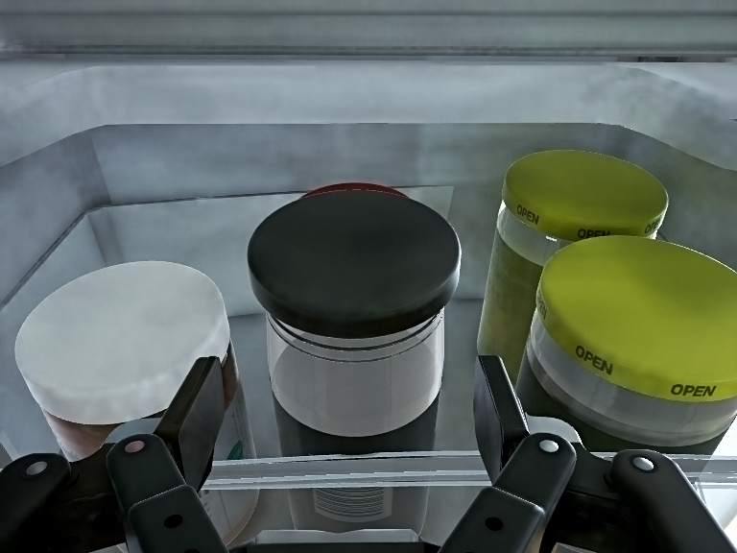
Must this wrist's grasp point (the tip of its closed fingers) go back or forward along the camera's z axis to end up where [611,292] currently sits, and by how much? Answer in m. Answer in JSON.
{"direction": "forward", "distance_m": 0.040}

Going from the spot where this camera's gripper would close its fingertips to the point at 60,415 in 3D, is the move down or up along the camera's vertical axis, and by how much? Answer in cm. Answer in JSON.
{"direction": "down", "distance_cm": 1.9}

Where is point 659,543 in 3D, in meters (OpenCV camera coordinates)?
(0.053, 0.049, 0.103)

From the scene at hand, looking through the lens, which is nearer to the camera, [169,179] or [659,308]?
[659,308]

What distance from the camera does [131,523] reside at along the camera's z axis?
0.10 meters

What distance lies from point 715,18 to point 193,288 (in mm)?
233

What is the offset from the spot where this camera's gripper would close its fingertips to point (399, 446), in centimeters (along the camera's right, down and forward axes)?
(1.7, 3.3, 2.3)

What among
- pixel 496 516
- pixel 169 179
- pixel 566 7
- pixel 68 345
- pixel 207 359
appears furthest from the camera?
pixel 169 179

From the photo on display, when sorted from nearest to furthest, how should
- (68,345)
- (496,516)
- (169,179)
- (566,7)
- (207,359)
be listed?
1. (496,516)
2. (207,359)
3. (68,345)
4. (566,7)
5. (169,179)

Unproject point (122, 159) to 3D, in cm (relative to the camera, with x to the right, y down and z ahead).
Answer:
(-14.2, -6.7, 32.5)

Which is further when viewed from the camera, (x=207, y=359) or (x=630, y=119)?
(x=630, y=119)

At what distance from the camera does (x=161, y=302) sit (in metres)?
0.22

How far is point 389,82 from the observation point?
0.23 meters

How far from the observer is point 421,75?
0.742 ft

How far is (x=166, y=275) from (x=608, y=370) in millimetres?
173

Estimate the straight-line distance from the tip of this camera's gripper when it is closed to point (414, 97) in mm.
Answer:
117

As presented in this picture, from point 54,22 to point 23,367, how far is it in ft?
0.44

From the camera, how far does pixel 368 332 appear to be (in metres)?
0.16

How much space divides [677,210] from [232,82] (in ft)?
0.76

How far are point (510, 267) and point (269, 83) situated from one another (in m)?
0.15

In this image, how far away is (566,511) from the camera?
0.12m

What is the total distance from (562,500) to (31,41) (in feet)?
0.82

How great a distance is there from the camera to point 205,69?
22.4 cm

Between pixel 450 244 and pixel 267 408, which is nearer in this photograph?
pixel 450 244

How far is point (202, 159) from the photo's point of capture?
331 mm

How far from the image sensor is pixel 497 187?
0.36 metres

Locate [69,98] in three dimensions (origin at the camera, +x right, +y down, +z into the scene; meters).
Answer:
(-0.120, -0.071, 0.225)
